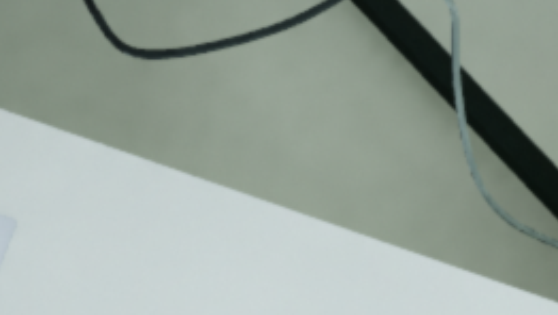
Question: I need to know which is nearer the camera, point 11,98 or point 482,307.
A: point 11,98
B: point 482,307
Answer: B

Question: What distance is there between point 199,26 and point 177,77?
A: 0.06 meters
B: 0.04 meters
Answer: B

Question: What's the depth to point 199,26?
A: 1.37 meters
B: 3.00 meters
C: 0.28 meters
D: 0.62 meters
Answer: B

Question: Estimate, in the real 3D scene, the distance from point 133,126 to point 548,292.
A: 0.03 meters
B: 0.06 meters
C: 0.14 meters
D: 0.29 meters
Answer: D

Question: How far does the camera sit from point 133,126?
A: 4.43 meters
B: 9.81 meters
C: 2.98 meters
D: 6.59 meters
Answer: C

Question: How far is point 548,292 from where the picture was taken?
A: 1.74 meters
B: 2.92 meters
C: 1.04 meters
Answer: B

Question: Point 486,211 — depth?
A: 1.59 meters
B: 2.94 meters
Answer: B

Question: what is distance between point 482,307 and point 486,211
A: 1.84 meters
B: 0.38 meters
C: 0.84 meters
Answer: C

